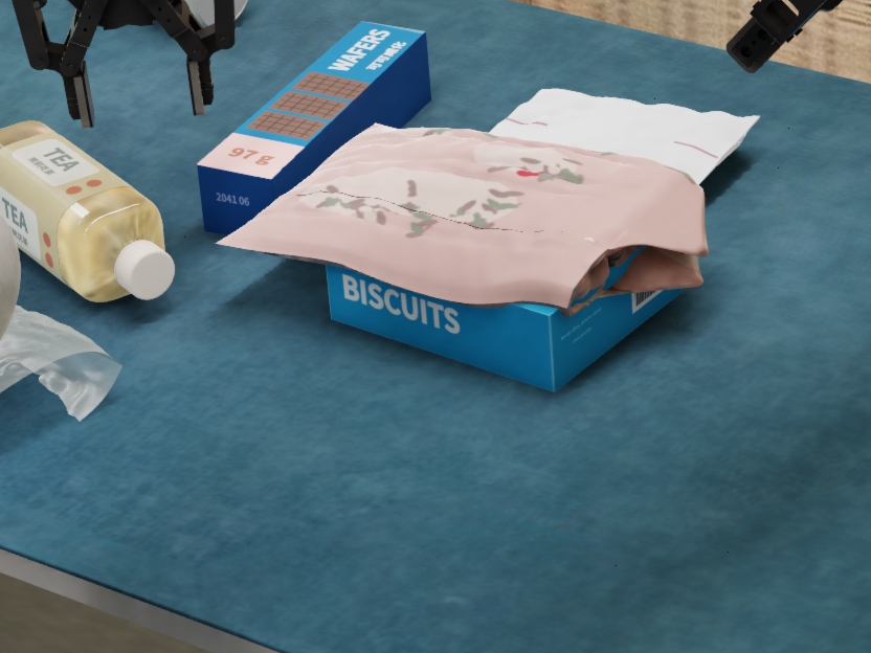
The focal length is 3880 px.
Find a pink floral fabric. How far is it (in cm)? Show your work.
Pixel: (593, 205)
Endpoints: (291, 189), (705, 255)
Size in the image = √((705 − 291)² + (255 − 189)²) = 419 px
Physical size ≈ 26.2 cm
Depth = focal length × physical size / size in the image = 3880 × 26.2 / 419 = 242.6 cm
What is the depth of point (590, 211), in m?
2.290
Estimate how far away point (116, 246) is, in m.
2.386
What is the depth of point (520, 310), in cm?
226.8
